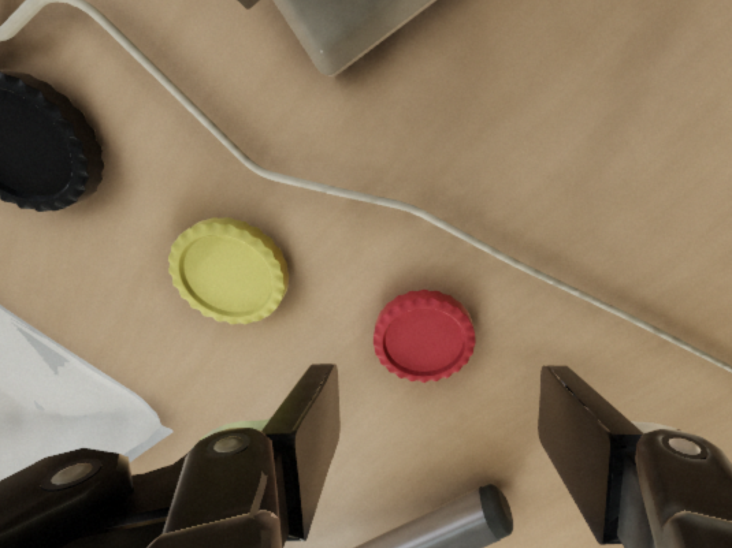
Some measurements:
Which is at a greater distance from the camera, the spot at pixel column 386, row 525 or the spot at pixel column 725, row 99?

the spot at pixel column 386, row 525

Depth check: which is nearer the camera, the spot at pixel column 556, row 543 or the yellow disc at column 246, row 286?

the yellow disc at column 246, row 286

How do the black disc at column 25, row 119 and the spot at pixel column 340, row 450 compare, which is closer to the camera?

the black disc at column 25, row 119

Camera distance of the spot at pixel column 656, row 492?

4.3 cm

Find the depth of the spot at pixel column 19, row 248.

12.8 cm

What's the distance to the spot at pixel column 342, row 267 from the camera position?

11.9 cm

